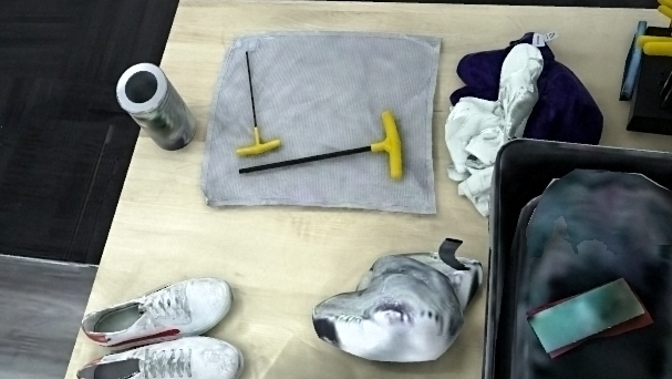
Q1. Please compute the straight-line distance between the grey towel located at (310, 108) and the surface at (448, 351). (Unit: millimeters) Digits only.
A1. 485

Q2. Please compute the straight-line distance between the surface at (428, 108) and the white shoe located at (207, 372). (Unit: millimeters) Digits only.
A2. 568

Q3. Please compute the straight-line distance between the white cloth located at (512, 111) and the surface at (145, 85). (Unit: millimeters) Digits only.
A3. 618

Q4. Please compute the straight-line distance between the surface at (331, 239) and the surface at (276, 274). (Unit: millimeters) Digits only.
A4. 107

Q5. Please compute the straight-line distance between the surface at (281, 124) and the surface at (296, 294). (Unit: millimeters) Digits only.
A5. 313

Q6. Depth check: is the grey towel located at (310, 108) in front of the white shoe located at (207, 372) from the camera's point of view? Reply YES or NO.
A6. NO

